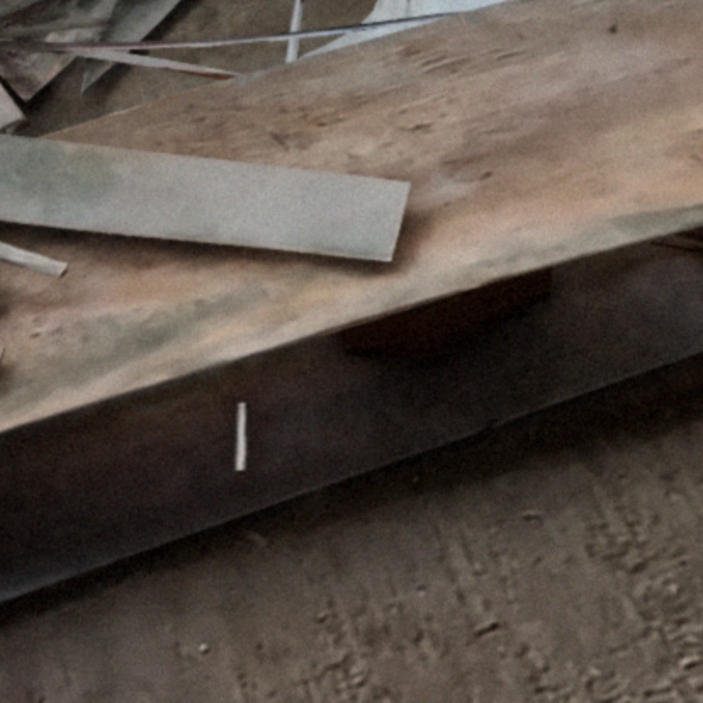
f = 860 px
From where this photo was taken, how far away is the pale veneer strip at x=219, y=204?
A. 70 cm B. 253 cm C. 133 cm D. 37 cm
D.
Is it the surface at x=123, y=33 or the surface at x=184, y=255 that's farther from the camera?
A. the surface at x=123, y=33 B. the surface at x=184, y=255
A.
is the surface at x=326, y=151 further away than 50 cm from cam
A. No B. Yes
A.
closer to camera: the surface at x=109, y=5 or the surface at x=73, y=187?
A. the surface at x=109, y=5 B. the surface at x=73, y=187
B.
How far is the surface at x=304, y=243 from where the picture was taken?
A. 20 cm B. 35 cm C. 63 cm
B.
What is the distance between the camera and the surface at x=506, y=121?
A. 37 cm B. 22 cm C. 60 cm D. 100 cm
A.
how far apart the surface at x=109, y=5 and the pale veneer strip at x=219, y=204
A. 23 cm B. 12 cm
A.
